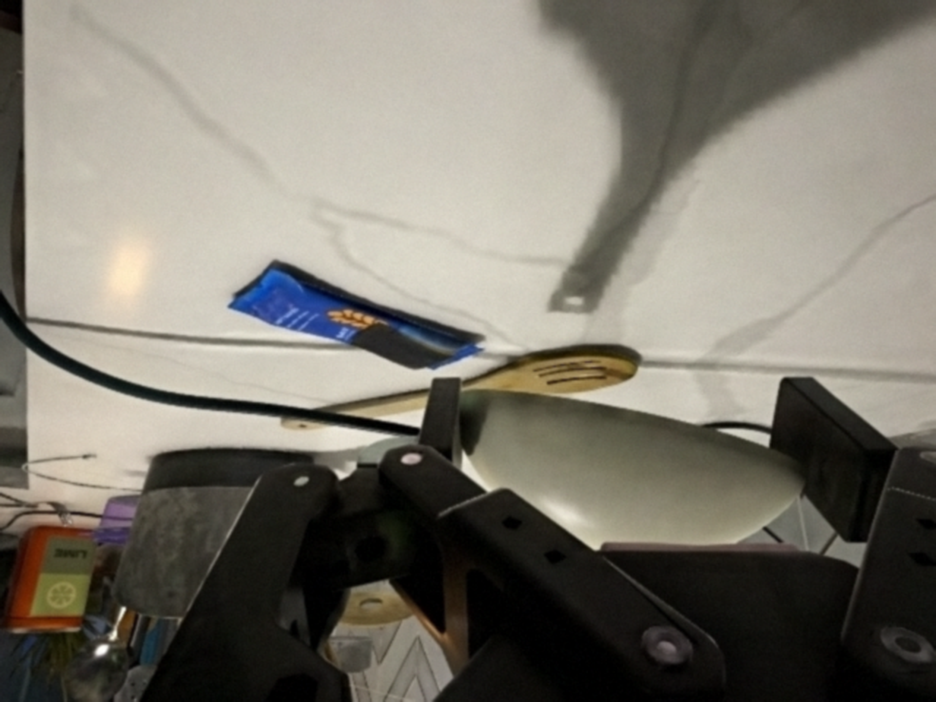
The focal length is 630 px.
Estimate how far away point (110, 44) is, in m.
0.18
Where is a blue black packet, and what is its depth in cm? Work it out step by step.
Position in the image: (369, 325)
Edges: (253, 289), (450, 362)
Size in the image = √((450 - 253)² + (362 - 289)²) = 210 px
Physical size ≈ 11.4 cm
Depth = focal length × physical size / size in the image = 630 × 11.4 / 210 = 34.2 cm
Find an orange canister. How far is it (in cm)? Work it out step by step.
Position in the image: (53, 594)
Edges: (13, 573), (88, 588)
Size in the image = √((88 - 13)² + (588 - 573)²) = 76 px
Physical size ≈ 15.4 cm
Depth = focal length × physical size / size in the image = 630 × 15.4 / 76 = 127.7 cm
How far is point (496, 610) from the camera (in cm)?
9.7
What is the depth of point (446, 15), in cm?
16.6
